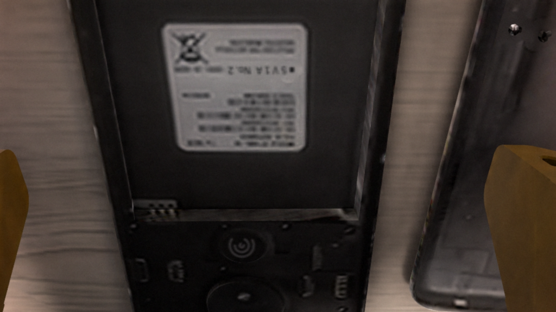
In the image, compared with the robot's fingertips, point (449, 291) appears lower.
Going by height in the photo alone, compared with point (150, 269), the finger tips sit higher.
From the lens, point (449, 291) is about 0.19 m away.
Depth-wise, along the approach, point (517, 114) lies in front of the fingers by 0.03 m.
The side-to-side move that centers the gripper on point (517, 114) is 0.06 m right.
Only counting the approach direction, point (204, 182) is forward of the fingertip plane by 0.03 m.
